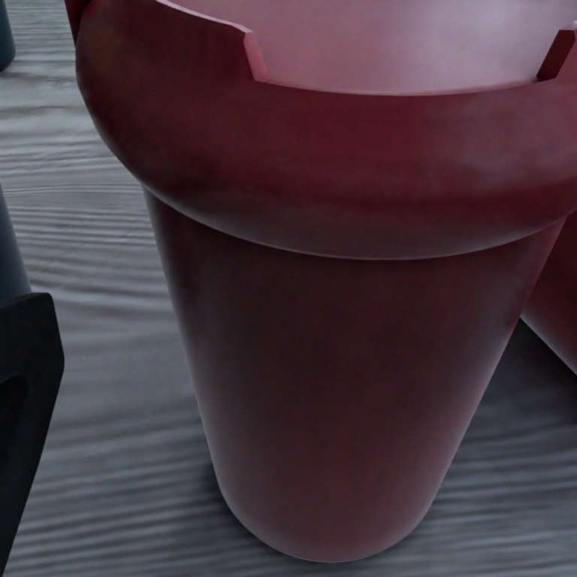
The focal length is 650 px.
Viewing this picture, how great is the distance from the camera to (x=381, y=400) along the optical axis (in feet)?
0.354

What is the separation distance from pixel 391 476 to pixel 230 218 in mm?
76

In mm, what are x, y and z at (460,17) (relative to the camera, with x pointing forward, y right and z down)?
(84, 22, -35)

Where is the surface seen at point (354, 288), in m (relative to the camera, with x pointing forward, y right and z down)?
(0.087, 0.009, 0.000)

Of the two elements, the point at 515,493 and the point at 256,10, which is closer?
the point at 256,10

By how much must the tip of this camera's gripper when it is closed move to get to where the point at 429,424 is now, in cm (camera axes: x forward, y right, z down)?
(1.4, 1.9, 1.9)

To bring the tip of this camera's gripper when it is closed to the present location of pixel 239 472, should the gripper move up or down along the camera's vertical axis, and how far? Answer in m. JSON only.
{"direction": "down", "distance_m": 0.035}

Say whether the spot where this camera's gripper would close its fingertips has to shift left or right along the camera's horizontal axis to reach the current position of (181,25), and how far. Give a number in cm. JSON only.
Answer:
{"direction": "left", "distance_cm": 1.9}

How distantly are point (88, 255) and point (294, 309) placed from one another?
177mm

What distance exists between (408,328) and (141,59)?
2.00 inches

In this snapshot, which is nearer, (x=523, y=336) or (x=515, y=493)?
(x=515, y=493)

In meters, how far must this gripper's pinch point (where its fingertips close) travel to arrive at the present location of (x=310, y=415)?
0.018

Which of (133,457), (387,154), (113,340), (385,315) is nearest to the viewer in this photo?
(387,154)

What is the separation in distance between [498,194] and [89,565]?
0.145m

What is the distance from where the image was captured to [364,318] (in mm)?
92

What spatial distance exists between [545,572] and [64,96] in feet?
1.001

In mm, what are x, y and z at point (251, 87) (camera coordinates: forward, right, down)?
(70, -4, -22)

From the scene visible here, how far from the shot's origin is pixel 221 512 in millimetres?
176

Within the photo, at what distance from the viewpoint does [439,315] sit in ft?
0.307

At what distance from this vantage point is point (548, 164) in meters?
0.071

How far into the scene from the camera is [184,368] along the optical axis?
0.694ft

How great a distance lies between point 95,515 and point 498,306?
0.128 m

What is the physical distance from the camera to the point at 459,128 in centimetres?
6.8

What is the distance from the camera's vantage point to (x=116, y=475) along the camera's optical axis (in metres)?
0.184

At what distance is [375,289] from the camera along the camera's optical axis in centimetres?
8.7

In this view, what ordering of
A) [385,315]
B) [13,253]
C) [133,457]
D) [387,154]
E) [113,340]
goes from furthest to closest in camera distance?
[113,340], [133,457], [13,253], [385,315], [387,154]

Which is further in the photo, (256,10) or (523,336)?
(523,336)
